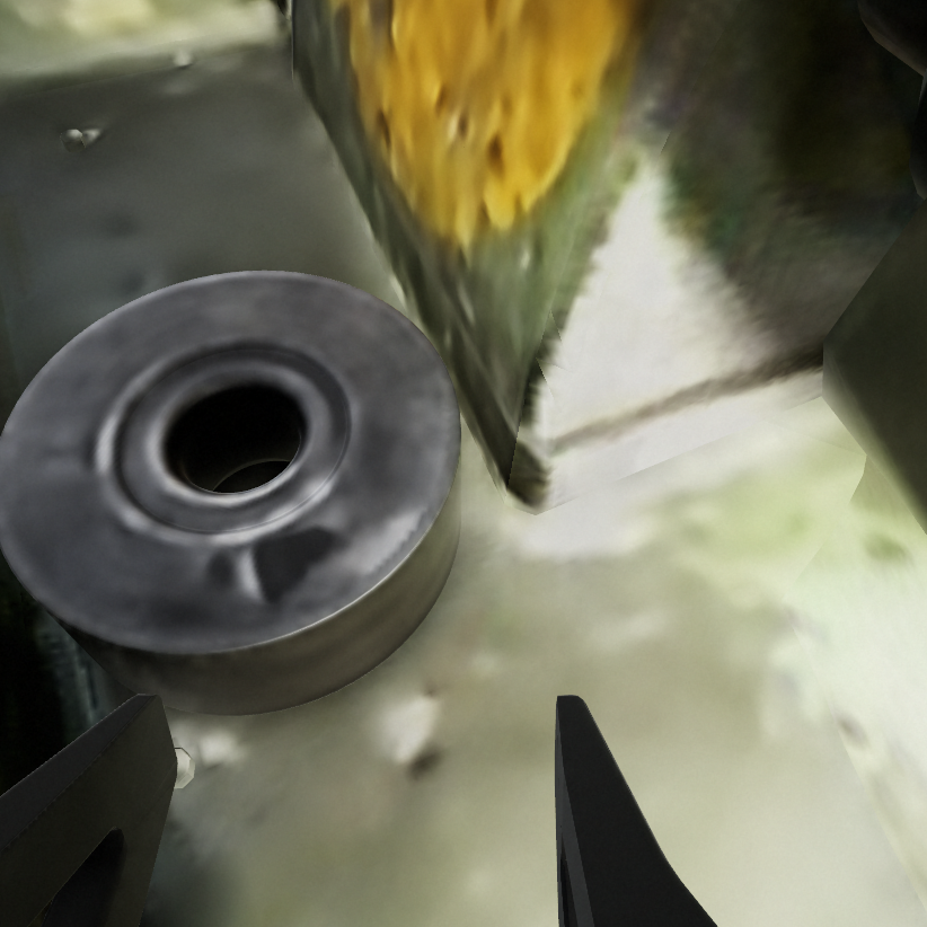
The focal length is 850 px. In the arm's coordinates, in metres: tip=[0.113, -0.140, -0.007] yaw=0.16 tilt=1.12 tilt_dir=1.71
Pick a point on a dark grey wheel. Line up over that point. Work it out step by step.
Dark grey wheel: pixel (165, 561)
Spot straight below the gripper: (400, 842)
Offset right in the picture: about -0.047 m
Offset up in the picture: about 0.041 m
Picture right, in the arm's axes = (cos(yaw), sin(yaw)) = (cos(0.16), sin(0.16)) = (0.987, 0.159)
Picture up, in the arm's axes = (-sin(yaw), cos(yaw)) = (-0.159, 0.987)
Move = offset right * picture right + offset up * picture up = -0.047 * (0.987, 0.159) + 0.041 * (-0.159, 0.987) = (-0.053, 0.033) m
Goal = tip + move = (0.113, -0.140) + (-0.053, 0.033) = (0.060, -0.107) m
Length of the move = sqrt((-0.053)^2 + 0.033^2) = 0.062 m
Lined up already (within 0.02 m)? 0.062 >= 0.02, so no
